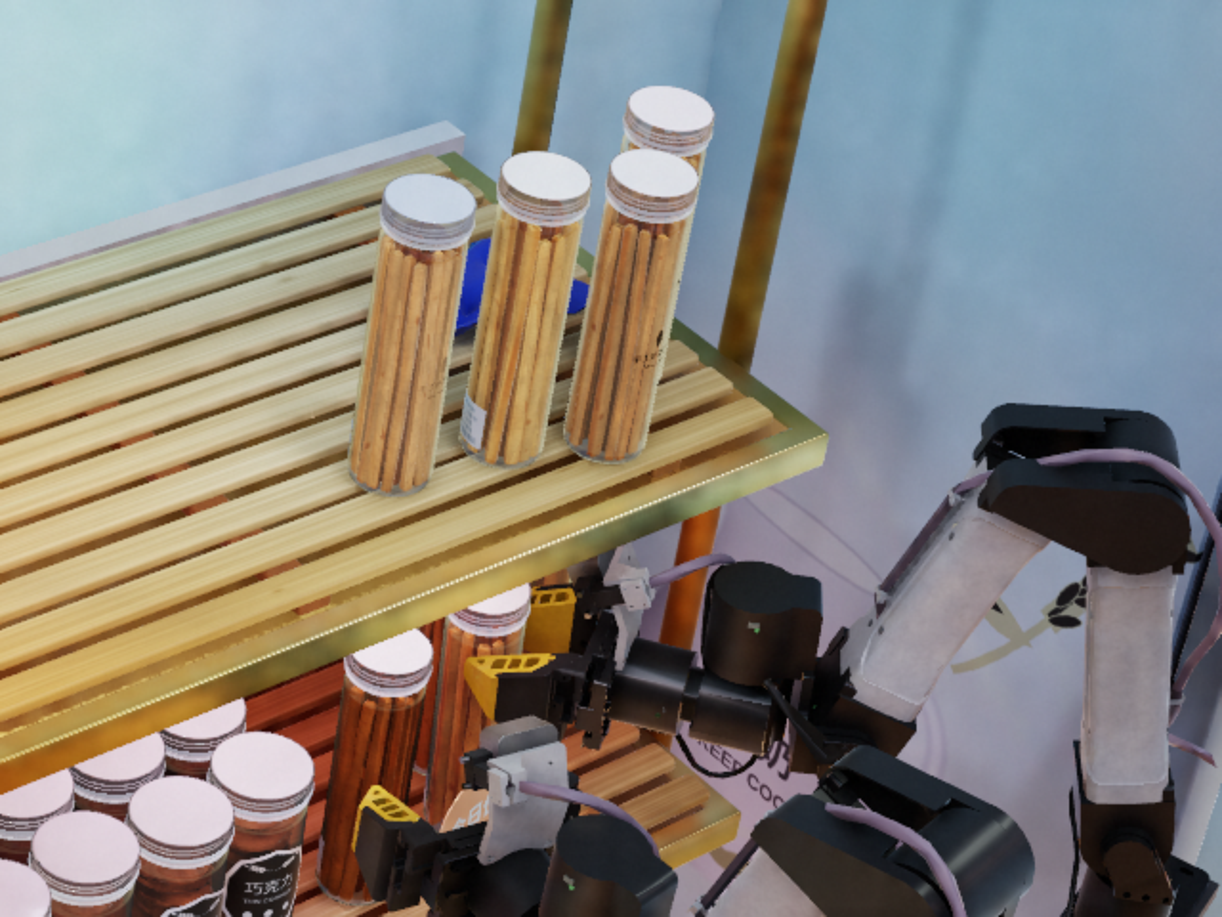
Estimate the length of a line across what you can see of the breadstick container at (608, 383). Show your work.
True size: about 5.2 cm
Opposite edges: (582, 324), (666, 339)
Size in the image = sqrt((666 - 582)^2 + (339 - 324)^2) = 85 px
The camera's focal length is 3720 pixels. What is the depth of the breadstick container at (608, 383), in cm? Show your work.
Depth = focal length * true size / size in the image = 3720 * 5.2 / 85 = 227.6 cm
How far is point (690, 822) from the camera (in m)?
2.619
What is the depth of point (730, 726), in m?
2.414
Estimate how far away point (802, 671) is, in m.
2.400
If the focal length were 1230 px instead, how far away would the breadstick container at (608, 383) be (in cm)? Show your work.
Depth = focal length * true size / size in the image = 1230 * 5.2 / 85 = 75.2 cm
